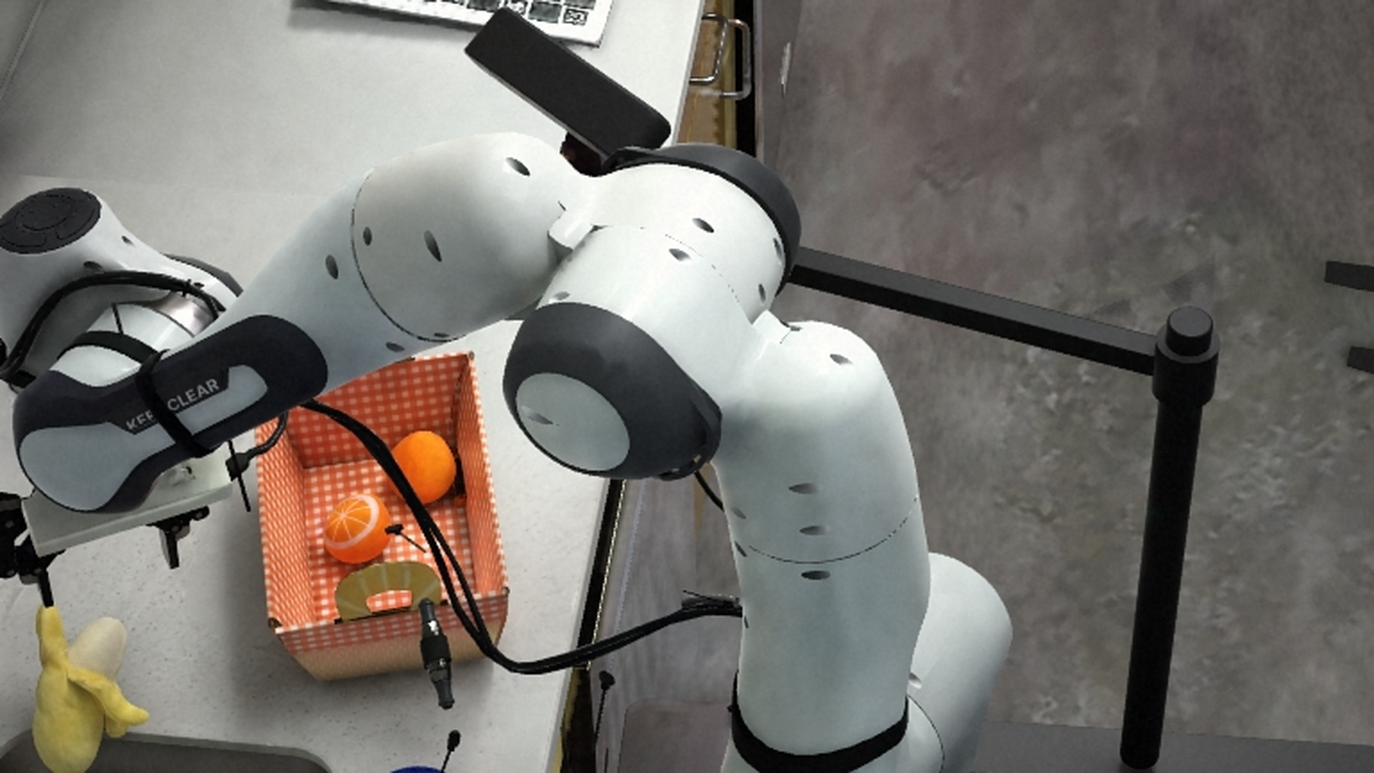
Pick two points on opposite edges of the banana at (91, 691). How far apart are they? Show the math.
True size ≈ 10.8 cm
Edge pixels: (89, 765), (94, 621)
Size in pixels = √((94 - 89)² + (765 - 621)²) = 144 px
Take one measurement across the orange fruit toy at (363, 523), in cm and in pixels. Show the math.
True size ≈ 5.6 cm
Edge pixels: (332, 555), (383, 504)
Size in pixels = √((383 - 332)² + (555 - 504)²) = 72 px
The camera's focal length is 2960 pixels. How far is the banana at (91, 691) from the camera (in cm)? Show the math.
Depth = focal length · true size / size in pixels = 2960 · 10.8 / 144 = 222.0 cm
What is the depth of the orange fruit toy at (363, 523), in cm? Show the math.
Depth = focal length · true size / size in pixels = 2960 · 5.6 / 72 = 230.2 cm
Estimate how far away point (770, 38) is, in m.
3.51
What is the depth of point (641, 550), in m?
2.63
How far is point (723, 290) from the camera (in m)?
1.60
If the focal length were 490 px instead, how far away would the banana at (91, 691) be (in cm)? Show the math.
Depth = focal length · true size / size in pixels = 490 · 10.8 / 144 = 36.8 cm
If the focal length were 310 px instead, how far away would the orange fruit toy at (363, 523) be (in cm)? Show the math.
Depth = focal length · true size / size in pixels = 310 · 5.6 / 72 = 24.1 cm
